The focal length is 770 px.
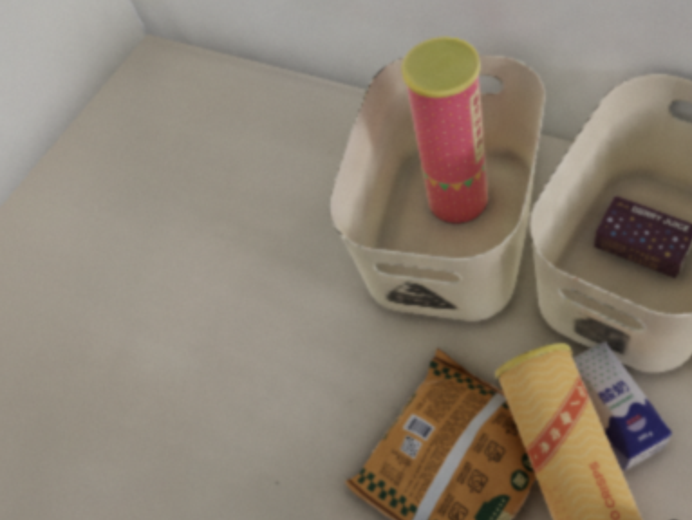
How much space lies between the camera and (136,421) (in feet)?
2.611

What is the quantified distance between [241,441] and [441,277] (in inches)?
10.22

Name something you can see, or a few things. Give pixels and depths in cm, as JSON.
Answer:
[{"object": "orange chips can", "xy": [570, 430], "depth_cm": 61.3}, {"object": "pink chips can", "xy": [441, 118], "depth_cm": 69.6}, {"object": "cream bin", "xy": [624, 139], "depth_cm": 78.0}, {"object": "purple juice box", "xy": [649, 228], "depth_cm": 75.3}, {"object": "orange snack bag", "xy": [463, 490], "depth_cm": 65.3}]

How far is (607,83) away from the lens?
77.2 centimetres

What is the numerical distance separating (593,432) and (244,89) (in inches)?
25.05

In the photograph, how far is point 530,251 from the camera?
0.806 metres

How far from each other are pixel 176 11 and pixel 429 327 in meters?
0.564

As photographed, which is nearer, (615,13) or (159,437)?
(615,13)

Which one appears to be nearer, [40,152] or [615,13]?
[615,13]

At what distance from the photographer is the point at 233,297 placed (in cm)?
85.1

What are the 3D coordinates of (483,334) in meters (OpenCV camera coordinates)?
(0.137, 0.075, 0.767)

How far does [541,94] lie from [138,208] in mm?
494

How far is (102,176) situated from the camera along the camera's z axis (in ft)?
3.237

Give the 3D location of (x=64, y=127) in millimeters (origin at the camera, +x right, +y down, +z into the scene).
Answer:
(-369, -175, 1042)

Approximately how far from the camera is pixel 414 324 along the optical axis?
789mm

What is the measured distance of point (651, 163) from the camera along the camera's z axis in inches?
31.71

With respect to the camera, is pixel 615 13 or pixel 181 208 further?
pixel 181 208

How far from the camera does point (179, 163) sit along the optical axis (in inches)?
38.28
